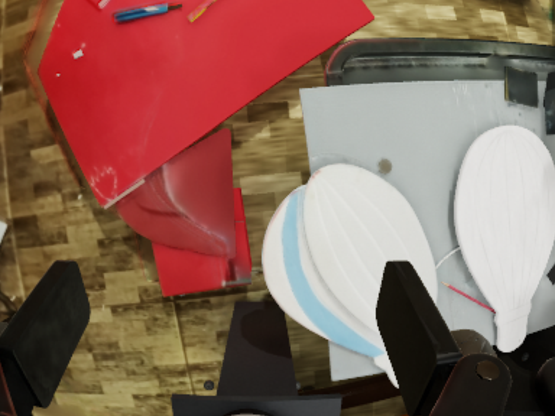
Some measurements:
Query: Quick one: depth of the dark red curved panel near (191, 207), in centimeters? A rough figure will do.
Result: 92
Query: How far does pixel (278, 249) lie from the point of view of this shot, in centimeters? A rough figure will do.
Result: 55
Query: Give me the depth of the red sheet near (151, 85). Answer in centimeters. A rough figure will do.
Result: 87
Query: Depth-wise, the white balloon cutout near (279, 259) or pixel (177, 247): which comes first?
Result: white balloon cutout near (279, 259)
Query: Is pixel (116, 204) or pixel (541, 168) the nearer one?
Result: pixel (541, 168)
Query: what is the distance from camera to pixel (185, 409) minus the distance to pixel (401, 386)
Answer in centimeters. A rough figure will do.
Result: 38
Query: please estimate depth for pixel (414, 383)
Answer in centimeters. A rough figure will do.
Result: 8
